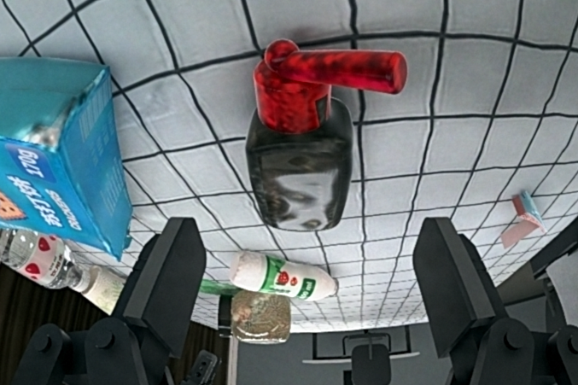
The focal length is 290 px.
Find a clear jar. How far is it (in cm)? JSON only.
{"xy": [253, 323], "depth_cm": 33.9}
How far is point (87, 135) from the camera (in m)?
0.108
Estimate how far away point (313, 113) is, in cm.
10.6
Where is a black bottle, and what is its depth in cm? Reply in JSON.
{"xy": [307, 162], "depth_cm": 12.1}
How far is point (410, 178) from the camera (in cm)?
18.2
